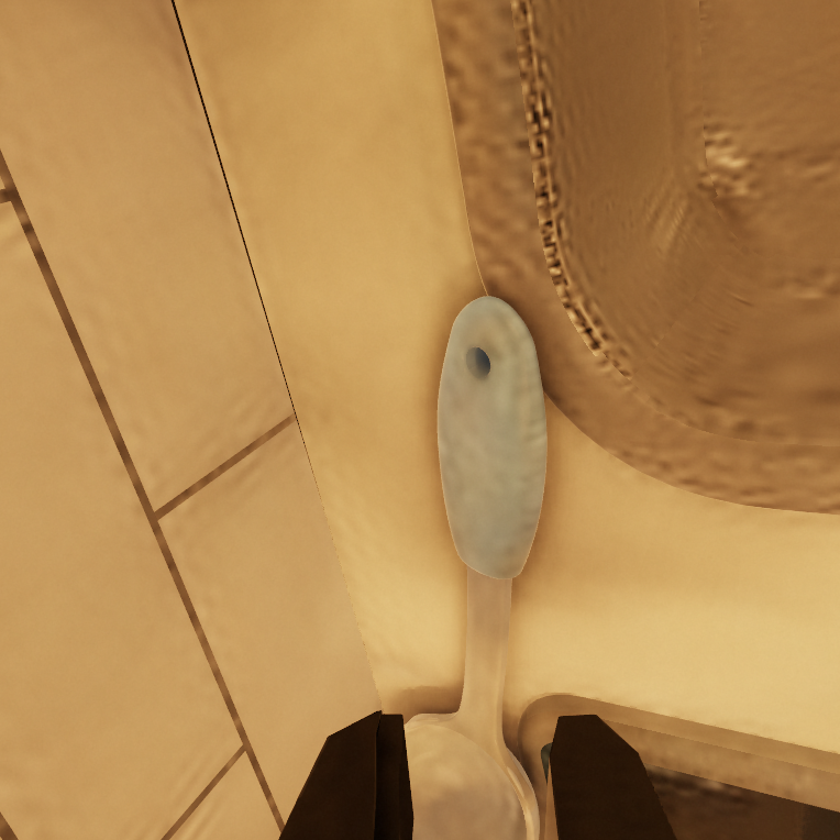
fingers -> the kitchen utensil at (508, 408): lateral, vertical, depth (m)? Return JSON. Positive means right and up and forward. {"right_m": 0.004, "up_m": 0.046, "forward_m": 0.024}
How far left or right, up or down, and forward or back must the fingertips move to reach the spot at (15, 99) (m)? Return JSON. Use signs: + is right and up and forward. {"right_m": -0.059, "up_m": 0.087, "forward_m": 0.032}
The spot at (214, 115) sideways from the fingers: how far (m)? Return JSON. Positive means right. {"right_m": -0.043}
